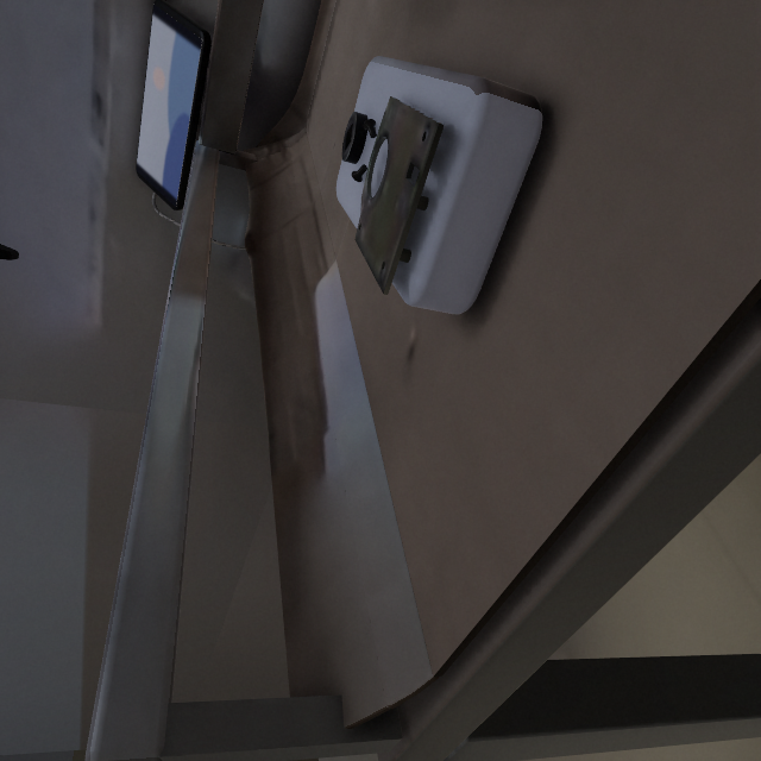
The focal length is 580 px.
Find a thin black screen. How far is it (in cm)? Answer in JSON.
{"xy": [187, 42], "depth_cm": 49.2}
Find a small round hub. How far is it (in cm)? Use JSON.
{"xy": [356, 127], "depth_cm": 23.7}
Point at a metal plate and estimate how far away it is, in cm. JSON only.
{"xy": [409, 140], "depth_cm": 17.3}
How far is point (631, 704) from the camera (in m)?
0.239
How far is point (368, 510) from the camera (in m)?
0.239
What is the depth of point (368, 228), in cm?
20.3
